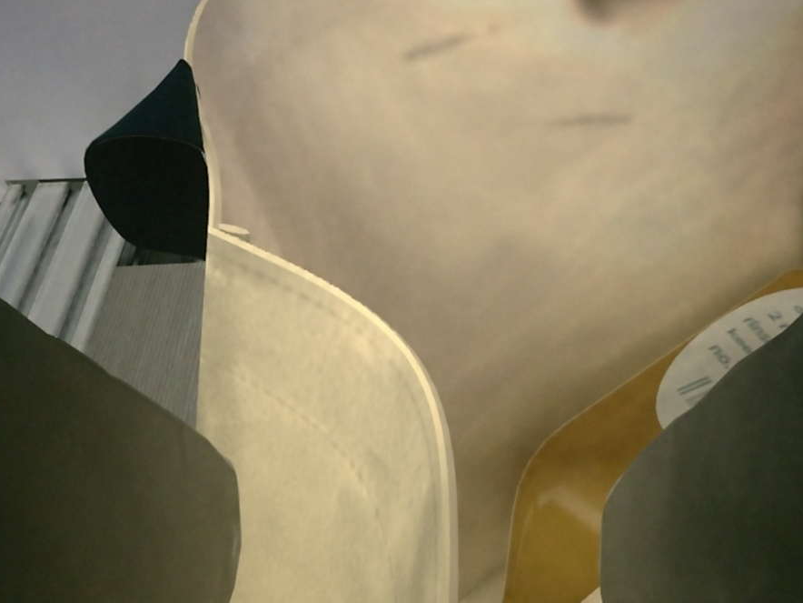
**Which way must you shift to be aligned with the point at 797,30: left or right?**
right

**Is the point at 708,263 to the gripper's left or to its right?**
right

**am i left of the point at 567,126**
yes

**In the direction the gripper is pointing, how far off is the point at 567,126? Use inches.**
10.0 in

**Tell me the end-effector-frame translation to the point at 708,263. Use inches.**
4.3 in right, 3.6 in down, 11.8 in forward

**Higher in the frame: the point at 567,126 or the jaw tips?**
the point at 567,126

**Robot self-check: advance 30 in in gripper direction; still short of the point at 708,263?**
no

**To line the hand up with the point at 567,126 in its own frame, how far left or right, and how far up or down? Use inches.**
1.7 in right, 0.9 in down

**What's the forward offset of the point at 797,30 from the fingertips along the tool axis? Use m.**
0.258 m

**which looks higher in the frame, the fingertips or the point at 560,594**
the fingertips

